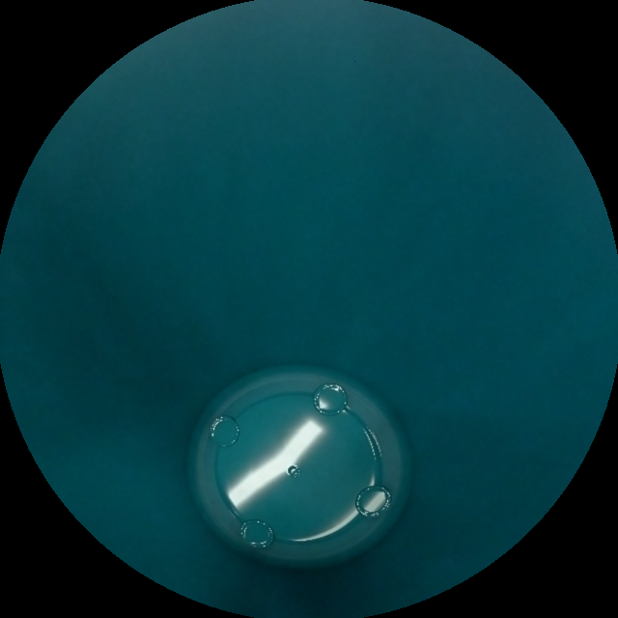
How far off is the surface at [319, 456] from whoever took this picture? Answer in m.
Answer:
0.148 metres.
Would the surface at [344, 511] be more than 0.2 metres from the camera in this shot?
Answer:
Nope.
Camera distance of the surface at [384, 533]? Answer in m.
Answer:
0.095 metres.
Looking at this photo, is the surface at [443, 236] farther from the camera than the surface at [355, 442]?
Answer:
Nope.
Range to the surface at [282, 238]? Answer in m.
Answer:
0.095 metres.
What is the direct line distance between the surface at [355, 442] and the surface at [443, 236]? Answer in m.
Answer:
0.163 metres.
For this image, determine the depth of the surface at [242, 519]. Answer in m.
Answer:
0.113 metres.
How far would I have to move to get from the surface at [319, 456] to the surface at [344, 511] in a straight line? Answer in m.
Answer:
0.055 metres.
